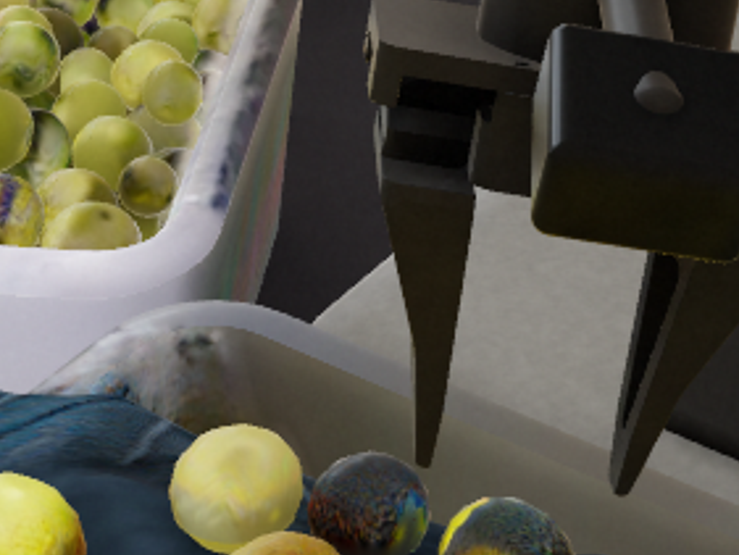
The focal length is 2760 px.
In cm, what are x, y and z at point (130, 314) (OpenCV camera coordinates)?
(-8.8, 1.4, 102.8)

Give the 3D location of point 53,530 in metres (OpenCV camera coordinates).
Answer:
(-0.074, 0.060, 0.658)

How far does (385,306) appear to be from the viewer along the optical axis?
1041 millimetres

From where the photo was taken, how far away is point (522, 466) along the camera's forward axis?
0.91 m

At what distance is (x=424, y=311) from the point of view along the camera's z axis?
0.61m

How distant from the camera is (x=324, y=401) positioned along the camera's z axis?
3.129 ft

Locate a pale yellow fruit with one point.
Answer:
(245, 461)

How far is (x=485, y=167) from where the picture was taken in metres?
0.59

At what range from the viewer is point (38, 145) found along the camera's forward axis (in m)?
1.15

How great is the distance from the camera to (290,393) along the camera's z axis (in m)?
0.96

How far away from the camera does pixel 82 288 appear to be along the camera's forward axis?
3.257 ft
